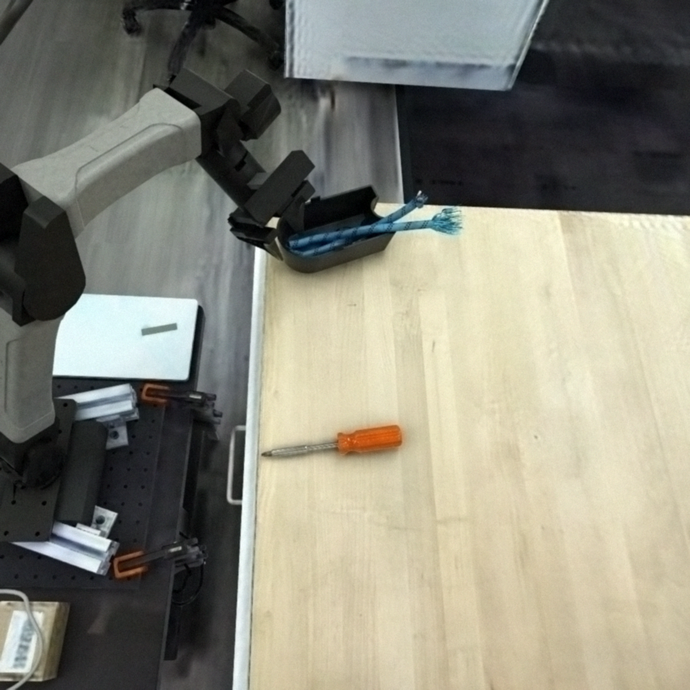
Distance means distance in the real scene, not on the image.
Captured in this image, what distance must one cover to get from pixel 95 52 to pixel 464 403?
2.110 metres

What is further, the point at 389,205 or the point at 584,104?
the point at 584,104

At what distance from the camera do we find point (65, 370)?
3.132 ft

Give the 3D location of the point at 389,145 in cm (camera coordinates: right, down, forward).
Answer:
(16.0, -72.2, 216.3)

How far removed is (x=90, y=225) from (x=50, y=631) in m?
1.440

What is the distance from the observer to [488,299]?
932mm

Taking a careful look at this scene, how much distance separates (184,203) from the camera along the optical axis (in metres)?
1.982

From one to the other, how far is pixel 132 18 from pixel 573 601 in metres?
2.383

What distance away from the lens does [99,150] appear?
1.836 feet

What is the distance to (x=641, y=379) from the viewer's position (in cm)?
89.8

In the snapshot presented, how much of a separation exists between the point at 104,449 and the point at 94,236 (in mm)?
1205

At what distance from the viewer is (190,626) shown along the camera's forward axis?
4.819ft

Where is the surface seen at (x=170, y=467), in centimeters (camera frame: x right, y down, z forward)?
(-26.8, 18.8, 91.4)

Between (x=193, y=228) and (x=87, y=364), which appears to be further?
(x=193, y=228)

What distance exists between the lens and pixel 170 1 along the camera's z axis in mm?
2148

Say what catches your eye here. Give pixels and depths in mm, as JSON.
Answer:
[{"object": "orange screwdriver", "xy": [366, 443], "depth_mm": 789}, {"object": "white cable", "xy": [37, 662], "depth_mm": 748}, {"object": "blue rope", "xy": [438, 224], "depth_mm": 893}]

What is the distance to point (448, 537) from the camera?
77.8cm

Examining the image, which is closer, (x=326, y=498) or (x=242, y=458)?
(x=326, y=498)
